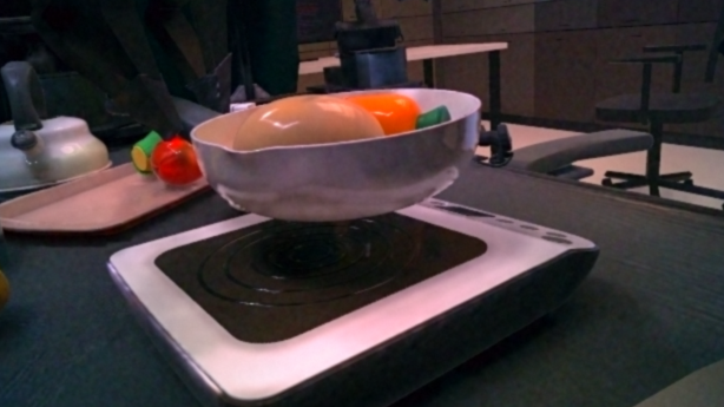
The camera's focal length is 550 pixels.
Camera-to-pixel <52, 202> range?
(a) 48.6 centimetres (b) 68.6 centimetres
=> (a)
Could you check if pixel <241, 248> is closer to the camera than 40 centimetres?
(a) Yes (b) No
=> (a)
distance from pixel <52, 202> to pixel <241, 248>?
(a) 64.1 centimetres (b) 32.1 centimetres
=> (b)
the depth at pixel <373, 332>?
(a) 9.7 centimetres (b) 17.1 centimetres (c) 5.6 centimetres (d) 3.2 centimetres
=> (b)
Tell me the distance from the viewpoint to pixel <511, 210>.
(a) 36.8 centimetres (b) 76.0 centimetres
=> (a)
